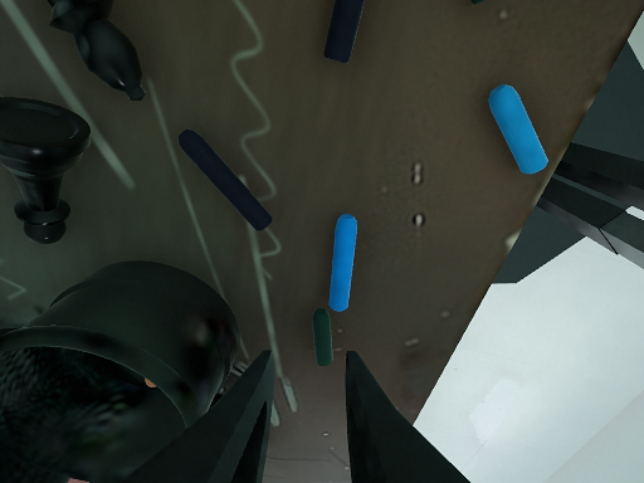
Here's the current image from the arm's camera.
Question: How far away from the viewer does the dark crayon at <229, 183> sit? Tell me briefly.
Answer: It's about 90 mm away.

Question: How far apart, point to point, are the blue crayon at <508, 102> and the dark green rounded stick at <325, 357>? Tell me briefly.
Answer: Around 98 mm, point to point.

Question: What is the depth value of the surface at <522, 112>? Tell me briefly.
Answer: About 81 mm.

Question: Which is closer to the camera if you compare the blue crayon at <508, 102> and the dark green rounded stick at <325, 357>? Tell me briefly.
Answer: The nearer one is the blue crayon.

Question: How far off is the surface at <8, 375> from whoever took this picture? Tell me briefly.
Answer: About 97 mm from the camera.

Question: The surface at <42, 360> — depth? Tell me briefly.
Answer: About 108 mm from the camera.

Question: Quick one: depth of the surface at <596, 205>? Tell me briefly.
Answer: About 615 mm from the camera.

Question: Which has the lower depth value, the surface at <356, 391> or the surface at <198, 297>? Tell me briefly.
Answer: The surface at <356, 391> is in front.

